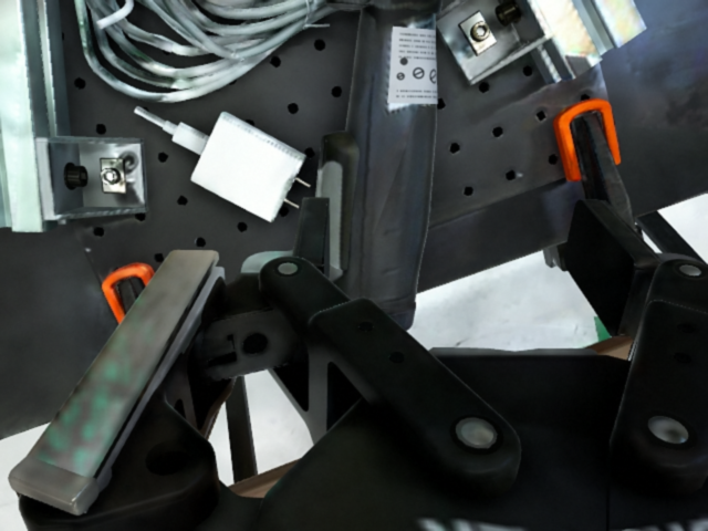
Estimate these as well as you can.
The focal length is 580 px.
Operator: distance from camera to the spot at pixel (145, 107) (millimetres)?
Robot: The spot at pixel (145, 107) sits about 311mm away.
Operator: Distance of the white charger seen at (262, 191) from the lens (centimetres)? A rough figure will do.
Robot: The depth is 30cm.
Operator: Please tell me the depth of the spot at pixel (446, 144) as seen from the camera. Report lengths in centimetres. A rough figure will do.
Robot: Depth: 32cm.
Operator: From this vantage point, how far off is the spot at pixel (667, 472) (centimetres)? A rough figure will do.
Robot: It's 7cm away.
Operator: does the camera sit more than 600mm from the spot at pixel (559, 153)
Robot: no
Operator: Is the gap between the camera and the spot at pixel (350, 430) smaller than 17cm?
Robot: yes
